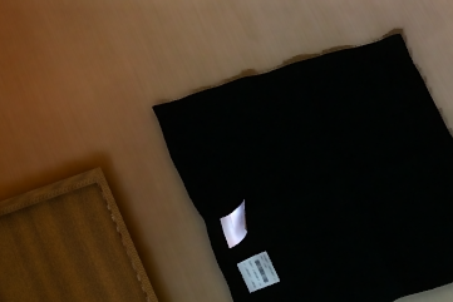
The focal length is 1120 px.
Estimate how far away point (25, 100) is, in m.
1.27
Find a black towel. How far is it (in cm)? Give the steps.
Position in the image: (299, 201)
Edge pixels: (207, 230), (452, 138)
Size in pixels = √((452 − 207)² + (230 − 138)²) = 262 px
Actual size ≈ 30.7 cm
Depth = focal length × actual size / size in pixels = 1120 × 30.7 / 262 = 131.2 cm
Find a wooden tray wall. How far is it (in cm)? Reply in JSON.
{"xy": [144, 282], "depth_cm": 117.8}
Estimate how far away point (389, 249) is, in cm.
122.4
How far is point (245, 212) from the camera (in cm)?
123.2
